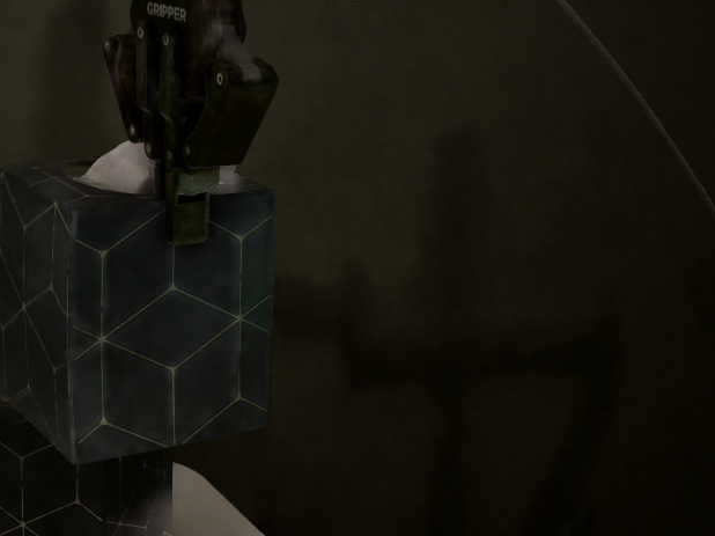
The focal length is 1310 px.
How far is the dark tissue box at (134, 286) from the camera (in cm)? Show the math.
Real span ~ 13.3 cm
Opposite edges: (134, 193), (134, 453)
Apparent span = 453 - 193 = 260 px
Distance = focal length * real span / apparent span = 1310 * 13.3 / 260 = 67.0 cm
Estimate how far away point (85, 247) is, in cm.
62.8
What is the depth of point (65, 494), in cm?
78.6
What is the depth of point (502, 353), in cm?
126.1
